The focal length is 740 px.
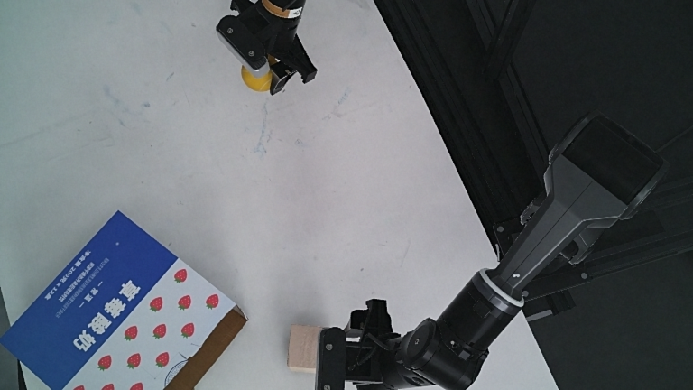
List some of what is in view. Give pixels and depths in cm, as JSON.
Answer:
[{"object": "cardboard box", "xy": [117, 319], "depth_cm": 96.3}]

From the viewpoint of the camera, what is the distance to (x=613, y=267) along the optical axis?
1.118 m

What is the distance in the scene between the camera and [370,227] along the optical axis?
113.9 centimetres

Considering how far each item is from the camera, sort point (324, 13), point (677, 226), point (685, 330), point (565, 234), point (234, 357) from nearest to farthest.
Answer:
1. point (565, 234)
2. point (234, 357)
3. point (324, 13)
4. point (677, 226)
5. point (685, 330)

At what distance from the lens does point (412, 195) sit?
1.157 m

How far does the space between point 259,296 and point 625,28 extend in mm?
779

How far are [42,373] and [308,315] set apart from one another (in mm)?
368

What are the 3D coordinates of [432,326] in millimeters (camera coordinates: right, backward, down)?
(87, -746, 133)

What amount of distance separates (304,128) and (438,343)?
21.70 inches

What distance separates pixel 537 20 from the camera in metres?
1.285

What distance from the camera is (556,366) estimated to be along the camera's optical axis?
1807 mm

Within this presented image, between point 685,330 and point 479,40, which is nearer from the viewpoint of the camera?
point 479,40

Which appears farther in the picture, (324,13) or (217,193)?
(324,13)

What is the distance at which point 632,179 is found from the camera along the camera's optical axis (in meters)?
0.679

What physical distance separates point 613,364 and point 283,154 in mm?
1096

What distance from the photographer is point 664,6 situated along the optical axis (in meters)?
1.295

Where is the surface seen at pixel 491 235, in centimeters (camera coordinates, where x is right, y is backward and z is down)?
(23.8, -120.9, 6.6)

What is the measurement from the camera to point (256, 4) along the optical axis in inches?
38.43
